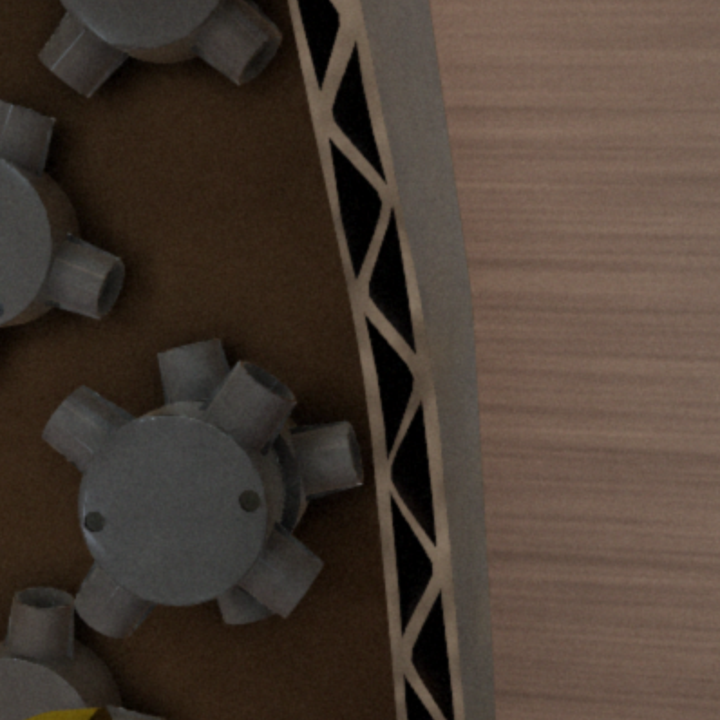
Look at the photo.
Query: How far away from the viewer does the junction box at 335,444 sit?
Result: 35.7 cm.
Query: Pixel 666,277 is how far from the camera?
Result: 36.8 cm.
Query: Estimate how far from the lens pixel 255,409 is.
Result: 32.7 cm.
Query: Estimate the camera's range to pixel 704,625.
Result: 37.9 cm.
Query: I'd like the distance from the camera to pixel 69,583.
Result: 39.8 cm.
